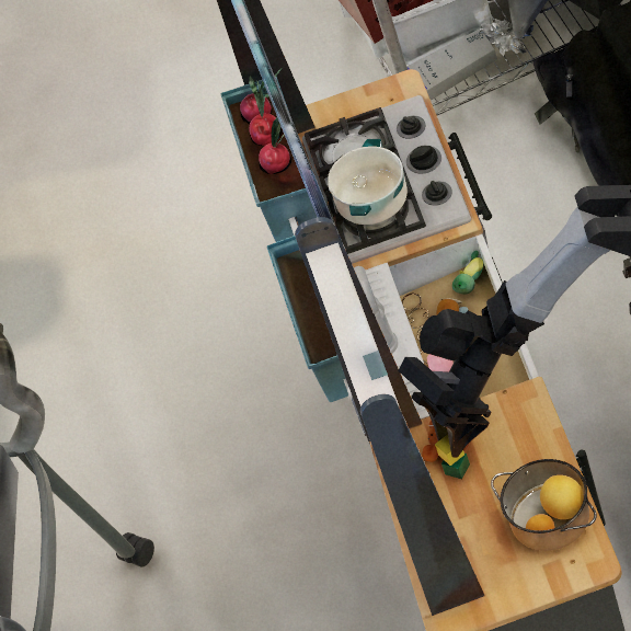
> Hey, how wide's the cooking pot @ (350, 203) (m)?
0.13 metres.
